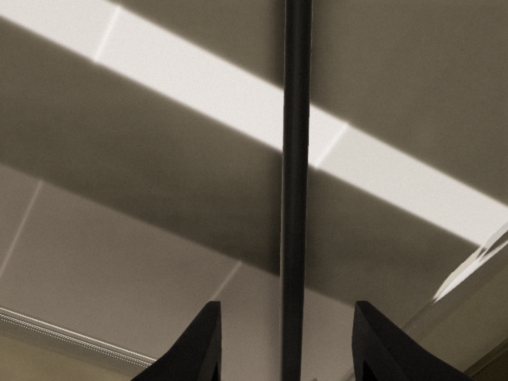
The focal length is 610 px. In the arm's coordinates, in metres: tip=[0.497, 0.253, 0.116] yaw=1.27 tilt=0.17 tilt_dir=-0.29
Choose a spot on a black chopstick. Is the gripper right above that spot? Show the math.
Black chopstick: at (290, 232)
Spot straight below the gripper: (284, 265)
Offset right in the image ≈ 0.001 m
Offset up in the image ≈ 0.013 m
Image right, in the arm's axes = (cos(yaw), sin(yaw)) = (cos(1.27), sin(1.27)) = (0.296, 0.955)
Image up, in the arm's axes = (-sin(yaw), cos(yaw)) = (-0.955, 0.296)
Move = offset right * image right + offset up * image up = 0.001 * (0.296, 0.955) + 0.013 * (-0.955, 0.296) = (-0.012, 0.005) m
Target = tip + move = (0.497, 0.253) + (-0.012, 0.005) = (0.485, 0.258) m
Distance to move = sqrt((-0.012)^2 + 0.005^2) = 0.013 m
Lined up (within 0.02 m)? 0.013 < 0.02, so yes
